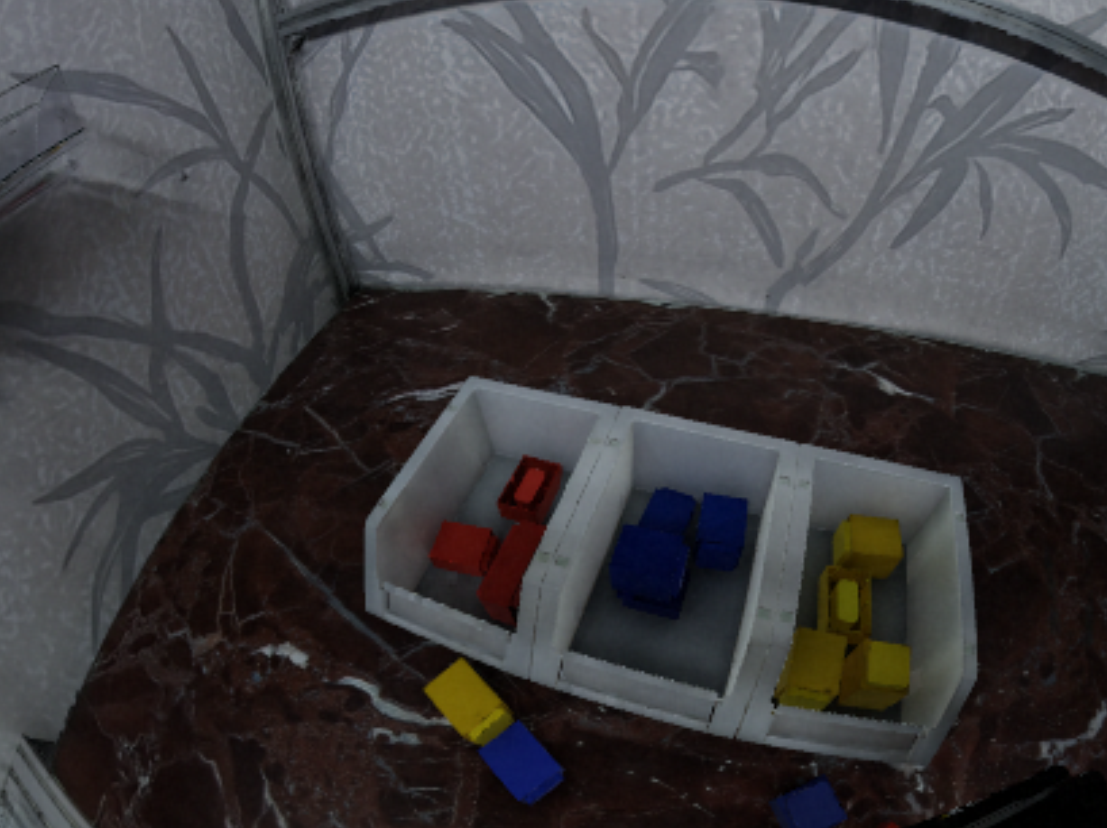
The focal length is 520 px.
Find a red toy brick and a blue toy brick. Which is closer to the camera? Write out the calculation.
Red toy brick: at (461, 545), depth ≈ 34.7 cm
Blue toy brick: at (659, 572), depth ≈ 29.6 cm
Depths: 29.6 < 34.7
Closer: blue toy brick
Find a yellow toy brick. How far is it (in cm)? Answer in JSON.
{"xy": [851, 618], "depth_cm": 29.2}
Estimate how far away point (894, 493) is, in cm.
31.6
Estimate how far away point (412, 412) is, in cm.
47.2
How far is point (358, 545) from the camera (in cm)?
36.7
